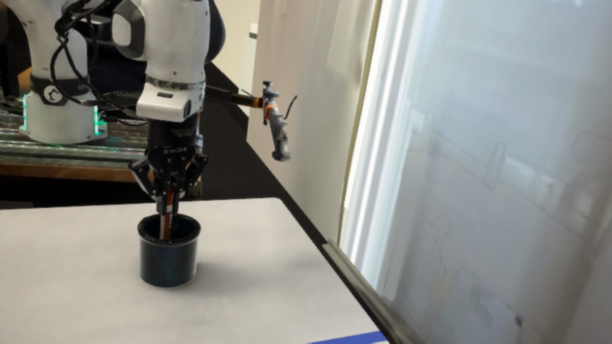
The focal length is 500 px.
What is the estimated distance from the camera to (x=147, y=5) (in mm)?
712

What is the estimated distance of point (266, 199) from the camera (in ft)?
3.999

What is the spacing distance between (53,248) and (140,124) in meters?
0.424

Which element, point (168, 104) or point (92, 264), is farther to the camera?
point (92, 264)

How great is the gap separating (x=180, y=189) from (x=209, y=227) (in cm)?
24.8

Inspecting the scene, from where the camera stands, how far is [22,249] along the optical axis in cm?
89.0

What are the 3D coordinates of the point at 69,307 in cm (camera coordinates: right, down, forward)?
(-36.2, 20.8, 76.7)

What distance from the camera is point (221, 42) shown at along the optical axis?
2.753 ft

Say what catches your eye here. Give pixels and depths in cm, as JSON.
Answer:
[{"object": "marker", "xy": [166, 224], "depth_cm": 83.9}, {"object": "dark mug", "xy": [172, 262], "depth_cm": 82.5}]

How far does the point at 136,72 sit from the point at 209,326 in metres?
0.816

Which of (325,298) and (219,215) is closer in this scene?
(325,298)

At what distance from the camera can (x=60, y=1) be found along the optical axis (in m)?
1.003

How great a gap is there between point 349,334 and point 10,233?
2.125 feet

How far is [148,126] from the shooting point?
764mm

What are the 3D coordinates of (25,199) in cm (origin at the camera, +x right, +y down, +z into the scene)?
(-63.1, 6.2, 112.5)

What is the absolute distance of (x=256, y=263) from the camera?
95.4 centimetres

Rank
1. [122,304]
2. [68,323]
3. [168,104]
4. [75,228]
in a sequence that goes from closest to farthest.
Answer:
[168,104] < [68,323] < [122,304] < [75,228]

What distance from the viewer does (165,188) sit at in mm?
802
